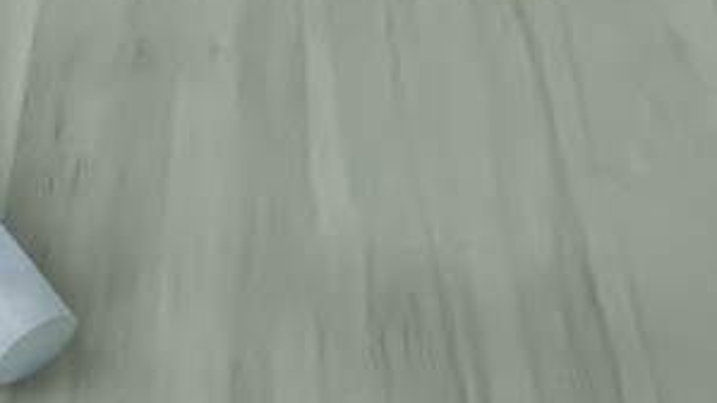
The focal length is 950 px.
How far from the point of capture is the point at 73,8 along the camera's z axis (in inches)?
7.00

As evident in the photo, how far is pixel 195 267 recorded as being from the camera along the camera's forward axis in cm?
15.2

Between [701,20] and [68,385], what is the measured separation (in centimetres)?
16.4

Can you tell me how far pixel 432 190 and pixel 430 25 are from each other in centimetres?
4.4

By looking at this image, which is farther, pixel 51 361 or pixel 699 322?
pixel 699 322

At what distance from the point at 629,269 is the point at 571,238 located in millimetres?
11

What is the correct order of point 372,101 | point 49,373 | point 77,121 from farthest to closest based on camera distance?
point 372,101
point 77,121
point 49,373

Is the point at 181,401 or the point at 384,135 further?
the point at 384,135

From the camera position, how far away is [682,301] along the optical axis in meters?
0.174

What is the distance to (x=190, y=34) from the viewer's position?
18.1 cm

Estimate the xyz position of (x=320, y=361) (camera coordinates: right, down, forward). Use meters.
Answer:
(-0.006, 0.025, 0.148)

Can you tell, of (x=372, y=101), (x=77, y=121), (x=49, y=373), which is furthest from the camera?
(x=372, y=101)

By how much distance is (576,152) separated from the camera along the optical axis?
0.620 ft

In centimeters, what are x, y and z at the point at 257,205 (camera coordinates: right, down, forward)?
(-1.7, 0.1, 16.2)

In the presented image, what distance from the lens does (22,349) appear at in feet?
0.415

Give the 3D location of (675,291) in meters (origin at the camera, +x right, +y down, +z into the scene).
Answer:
(0.056, 0.016, 0.174)

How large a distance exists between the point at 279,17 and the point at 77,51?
0.134 ft

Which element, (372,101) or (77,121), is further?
(372,101)

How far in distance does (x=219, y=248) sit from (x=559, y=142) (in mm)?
73

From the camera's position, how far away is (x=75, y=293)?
144 mm

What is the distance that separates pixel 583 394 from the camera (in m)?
0.157

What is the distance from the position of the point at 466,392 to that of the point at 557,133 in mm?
63

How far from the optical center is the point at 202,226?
157mm
